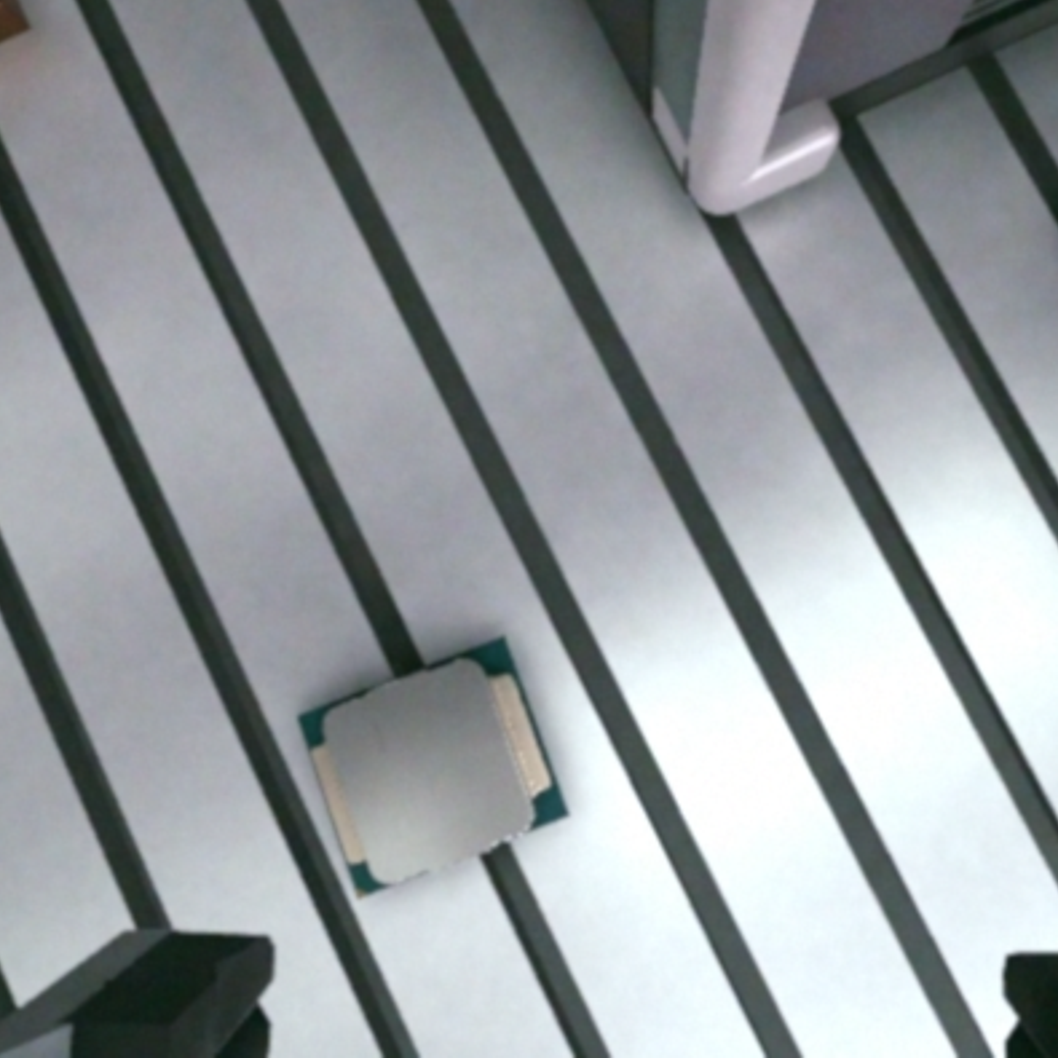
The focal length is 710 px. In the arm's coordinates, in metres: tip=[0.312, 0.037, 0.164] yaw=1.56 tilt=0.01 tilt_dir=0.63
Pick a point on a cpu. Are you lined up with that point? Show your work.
Cpu: at (470, 740)
Going straight down, the gripper lands at: (637, 735)
Gap right in the image ≈ -0.040 m
Gap up in the image ≈ 0.003 m
Image right, in the arm's axes = (cos(yaw), sin(yaw)) = (cos(1.56), sin(1.56)) = (0.011, 1.000)
Image up, in the arm's axes = (-sin(yaw), cos(yaw)) = (-1.000, 0.011)
Move = gap right × image right + gap up × image up = -0.040 × (0.011, 1.000) + 0.003 × (-1.000, 0.011) = (-0.003, -0.040) m
Target = tip + move = (0.312, 0.037) + (-0.003, -0.040) = (0.309, -0.003) m
Length of the move = √((-0.003)² + (-0.040)²) = 0.040 m
Lined up (within 0.02 m)? 0.040 ≥ 0.02, so no
